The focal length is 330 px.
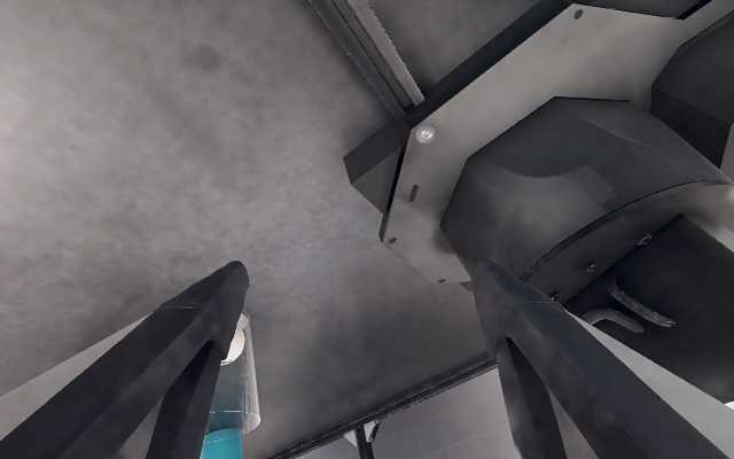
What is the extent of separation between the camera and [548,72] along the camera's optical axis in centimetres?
16.0

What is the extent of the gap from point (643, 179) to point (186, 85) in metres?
0.218

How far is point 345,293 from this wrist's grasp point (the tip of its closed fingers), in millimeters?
237

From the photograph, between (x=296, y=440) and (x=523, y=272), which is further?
(x=296, y=440)

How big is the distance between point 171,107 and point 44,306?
21.6 cm

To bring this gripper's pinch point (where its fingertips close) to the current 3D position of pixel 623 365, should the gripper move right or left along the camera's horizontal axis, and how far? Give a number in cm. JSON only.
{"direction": "right", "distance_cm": 5.1}

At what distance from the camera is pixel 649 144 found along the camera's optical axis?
14.6 cm

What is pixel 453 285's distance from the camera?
1.244ft

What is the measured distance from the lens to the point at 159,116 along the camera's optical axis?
0.179 metres

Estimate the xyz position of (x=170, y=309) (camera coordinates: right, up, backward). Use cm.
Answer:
(-5.0, -2.0, -8.3)

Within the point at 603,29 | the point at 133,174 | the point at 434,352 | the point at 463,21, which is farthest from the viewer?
the point at 434,352

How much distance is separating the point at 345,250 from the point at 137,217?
0.515ft

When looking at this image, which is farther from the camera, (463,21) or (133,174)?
(133,174)

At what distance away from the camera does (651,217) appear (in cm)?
13.4

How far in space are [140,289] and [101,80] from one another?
0.175m

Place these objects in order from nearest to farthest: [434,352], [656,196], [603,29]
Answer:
[656,196]
[603,29]
[434,352]

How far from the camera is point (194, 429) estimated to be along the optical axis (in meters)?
0.084

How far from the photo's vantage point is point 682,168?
0.446 feet

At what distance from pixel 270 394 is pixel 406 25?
503mm

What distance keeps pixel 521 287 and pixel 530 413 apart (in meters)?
0.031

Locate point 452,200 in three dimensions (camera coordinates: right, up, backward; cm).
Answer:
(5.3, 1.8, -20.4)

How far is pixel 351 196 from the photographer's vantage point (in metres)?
0.250

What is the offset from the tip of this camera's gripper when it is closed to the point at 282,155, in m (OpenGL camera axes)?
(-0.053, 0.061, -0.100)

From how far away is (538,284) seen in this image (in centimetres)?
15.4

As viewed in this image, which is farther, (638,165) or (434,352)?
(434,352)

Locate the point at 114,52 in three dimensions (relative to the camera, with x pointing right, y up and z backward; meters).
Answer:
(-0.120, 0.084, -0.155)

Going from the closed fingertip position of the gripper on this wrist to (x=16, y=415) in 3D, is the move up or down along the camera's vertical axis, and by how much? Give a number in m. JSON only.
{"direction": "down", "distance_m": 0.018}
